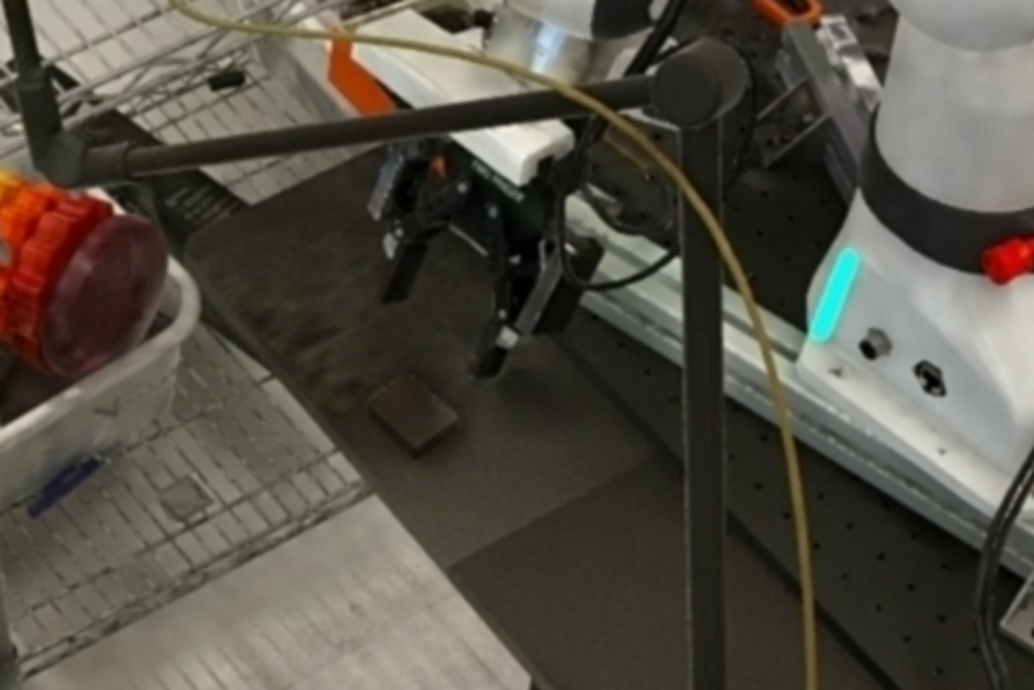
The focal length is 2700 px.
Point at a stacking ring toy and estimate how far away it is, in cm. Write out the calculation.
Position in the image: (120, 286)
Edges: (66, 377), (145, 219)
Span in pixels = √((145 − 66)² + (377 − 219)²) = 177 px
True span ≈ 14.6 cm
Distance = focal length × true span ÷ span in pixels = 2700 × 14.6 ÷ 177 = 222.7 cm
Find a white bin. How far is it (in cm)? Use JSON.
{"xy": [41, 429], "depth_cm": 227.6}
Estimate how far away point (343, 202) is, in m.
1.71
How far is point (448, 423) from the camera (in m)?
1.57
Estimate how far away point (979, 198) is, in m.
1.41
